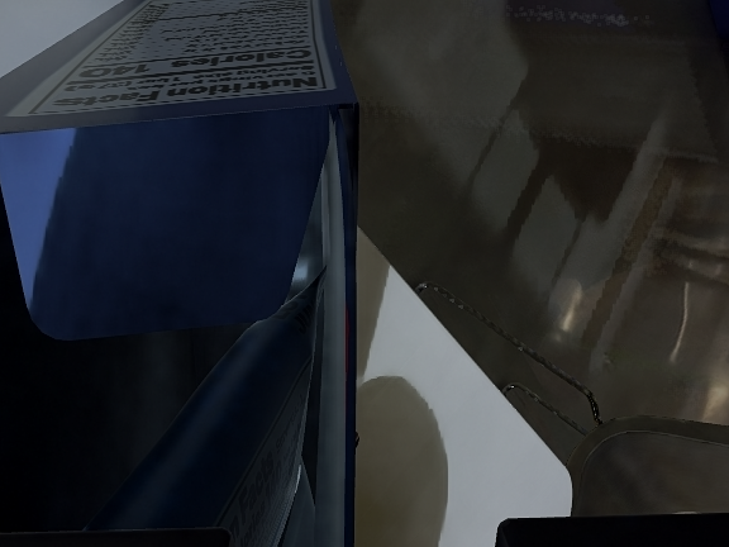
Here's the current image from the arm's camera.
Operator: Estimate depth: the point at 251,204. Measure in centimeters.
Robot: Approximately 8.9 centimeters.
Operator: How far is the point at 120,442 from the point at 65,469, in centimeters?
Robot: About 3.5 centimeters.
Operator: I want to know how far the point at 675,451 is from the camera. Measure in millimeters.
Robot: The depth is 1516 millimeters.
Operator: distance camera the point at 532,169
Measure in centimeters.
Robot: The point at 532,169 sits about 199.2 centimeters away.
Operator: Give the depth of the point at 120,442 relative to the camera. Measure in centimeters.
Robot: 16.8 centimeters.
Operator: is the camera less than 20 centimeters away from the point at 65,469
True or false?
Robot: true
